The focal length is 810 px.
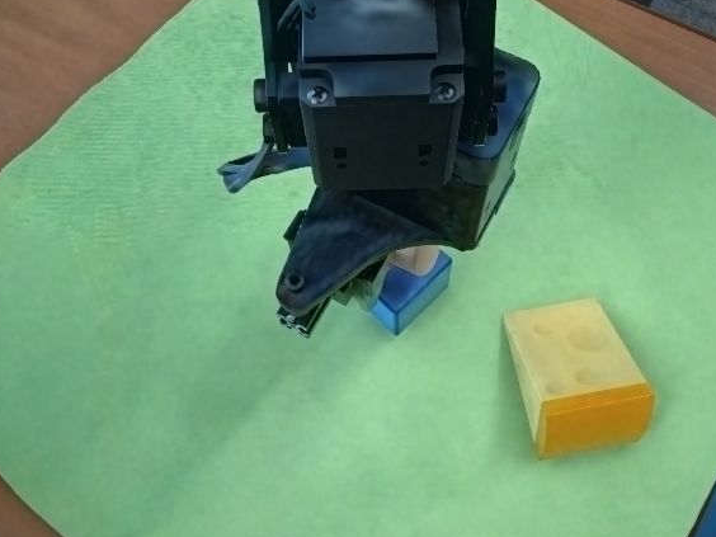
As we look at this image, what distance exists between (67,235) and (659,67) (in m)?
0.256

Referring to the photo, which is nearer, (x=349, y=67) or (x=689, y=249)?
(x=349, y=67)

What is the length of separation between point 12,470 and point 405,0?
236mm

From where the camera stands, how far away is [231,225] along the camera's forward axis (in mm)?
326

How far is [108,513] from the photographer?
0.288 m

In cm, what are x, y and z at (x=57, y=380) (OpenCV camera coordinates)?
(-11.2, 4.2, 30.7)

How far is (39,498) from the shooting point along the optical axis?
0.291 meters

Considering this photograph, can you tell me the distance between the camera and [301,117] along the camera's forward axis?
0.150 m

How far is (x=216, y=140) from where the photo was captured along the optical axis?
0.340 meters

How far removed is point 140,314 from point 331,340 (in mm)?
75

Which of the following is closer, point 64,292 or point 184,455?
point 184,455

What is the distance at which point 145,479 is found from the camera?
0.292 metres

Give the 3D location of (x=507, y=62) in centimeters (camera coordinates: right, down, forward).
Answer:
(3.3, -4.5, 17.8)

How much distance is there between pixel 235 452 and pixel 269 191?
10.5 centimetres

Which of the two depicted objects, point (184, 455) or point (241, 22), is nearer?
point (184, 455)

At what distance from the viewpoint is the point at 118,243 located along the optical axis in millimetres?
325

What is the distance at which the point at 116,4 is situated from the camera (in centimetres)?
36.9
